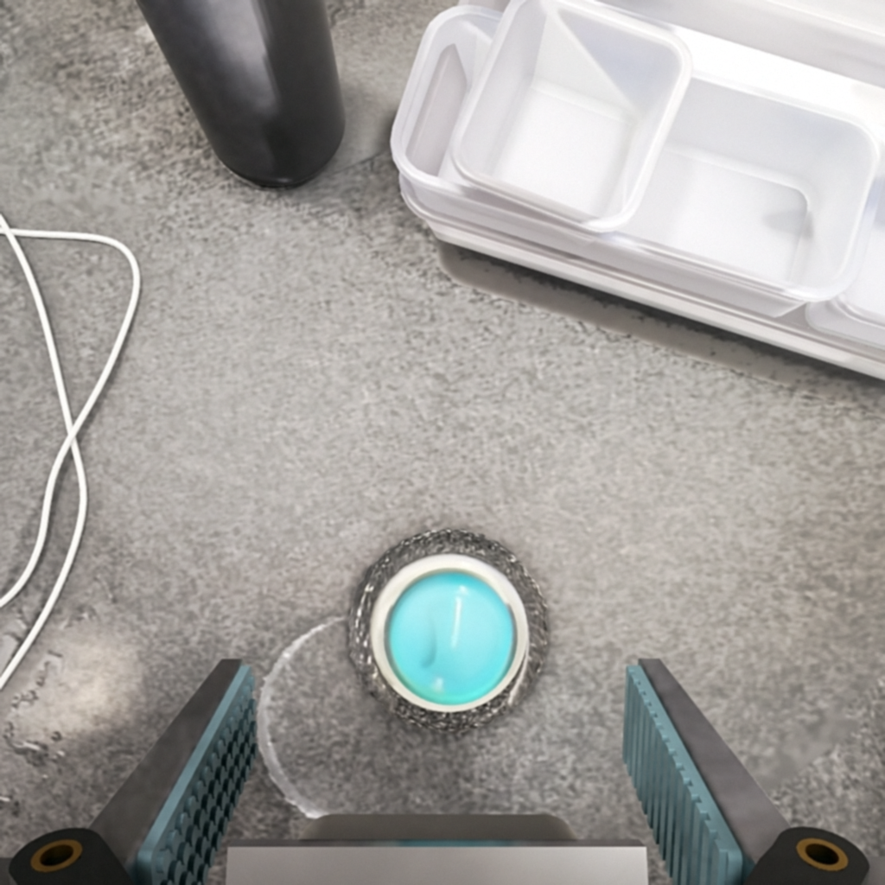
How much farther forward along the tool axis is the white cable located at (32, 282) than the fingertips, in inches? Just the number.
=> 8.5
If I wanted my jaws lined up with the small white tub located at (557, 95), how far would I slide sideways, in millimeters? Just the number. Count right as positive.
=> 51
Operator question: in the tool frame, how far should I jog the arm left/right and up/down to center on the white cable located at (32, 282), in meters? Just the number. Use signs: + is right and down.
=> -0.196, -0.097
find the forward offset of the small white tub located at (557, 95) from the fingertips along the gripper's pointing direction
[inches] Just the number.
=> 8.0
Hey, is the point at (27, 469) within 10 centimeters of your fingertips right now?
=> no
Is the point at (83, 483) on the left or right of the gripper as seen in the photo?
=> left
